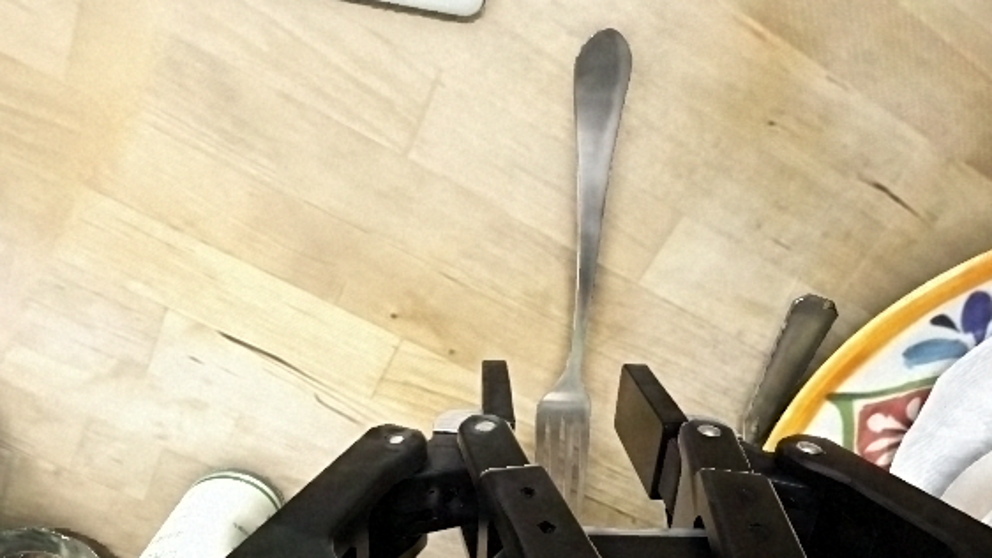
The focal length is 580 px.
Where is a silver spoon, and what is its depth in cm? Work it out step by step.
Pixel: (788, 373)
Opposite edges: (743, 432), (822, 296)
Size in pixels = sqrt((822 - 743)^2 + (432 - 296)^2) = 157 px
Real size ≈ 6.7 cm
Distance from the camera = focal length * real size / size in pixels = 580 * 6.7 / 157 = 24.8 cm
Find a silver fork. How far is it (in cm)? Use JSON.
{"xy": [593, 66], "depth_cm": 21.2}
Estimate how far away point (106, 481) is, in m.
0.28
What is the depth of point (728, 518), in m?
0.09
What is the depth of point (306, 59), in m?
0.21
